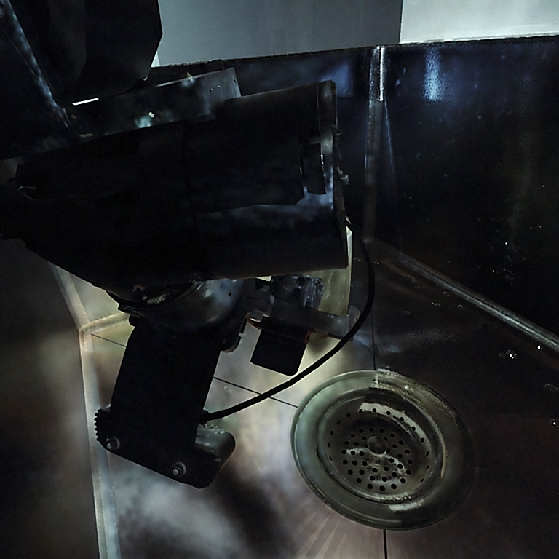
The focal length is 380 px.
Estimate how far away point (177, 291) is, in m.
0.16
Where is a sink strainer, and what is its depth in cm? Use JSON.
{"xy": [401, 453], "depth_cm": 26.4}
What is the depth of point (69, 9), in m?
0.10
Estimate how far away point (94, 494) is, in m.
0.22
